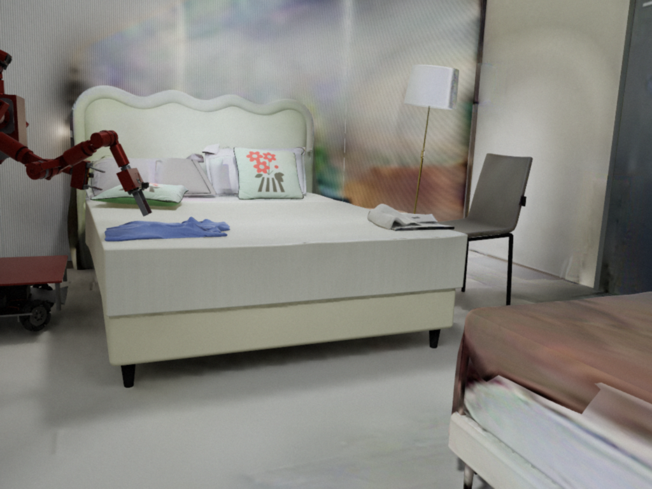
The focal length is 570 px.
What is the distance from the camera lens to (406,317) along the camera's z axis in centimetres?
242.8

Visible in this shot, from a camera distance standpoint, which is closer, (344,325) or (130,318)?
(130,318)

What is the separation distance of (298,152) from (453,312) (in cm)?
193.0

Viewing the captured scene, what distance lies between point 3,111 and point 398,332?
1.797 m

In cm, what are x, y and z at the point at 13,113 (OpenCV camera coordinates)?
(-131.7, -55.2, 238.8)

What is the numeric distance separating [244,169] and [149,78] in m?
0.926

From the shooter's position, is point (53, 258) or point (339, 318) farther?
point (53, 258)

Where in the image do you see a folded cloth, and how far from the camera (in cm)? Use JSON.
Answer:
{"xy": [411, 223], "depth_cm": 254.5}

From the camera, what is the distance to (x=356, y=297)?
7.600 ft

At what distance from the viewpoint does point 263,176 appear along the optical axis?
11.873 ft

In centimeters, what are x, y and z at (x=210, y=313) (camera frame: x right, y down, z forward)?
(-42.5, 25.4, 208.3)

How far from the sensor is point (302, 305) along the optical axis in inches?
87.60

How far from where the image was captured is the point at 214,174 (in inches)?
147.20

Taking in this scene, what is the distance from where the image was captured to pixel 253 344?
2.173 m

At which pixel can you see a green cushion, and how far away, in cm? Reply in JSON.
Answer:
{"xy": [279, 174], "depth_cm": 366.3}

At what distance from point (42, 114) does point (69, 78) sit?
28.6 centimetres

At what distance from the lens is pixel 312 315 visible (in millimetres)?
2249

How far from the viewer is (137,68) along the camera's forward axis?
375.3cm

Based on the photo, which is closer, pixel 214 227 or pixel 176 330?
pixel 176 330

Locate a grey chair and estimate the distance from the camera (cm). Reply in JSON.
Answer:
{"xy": [483, 223], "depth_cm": 333.7}
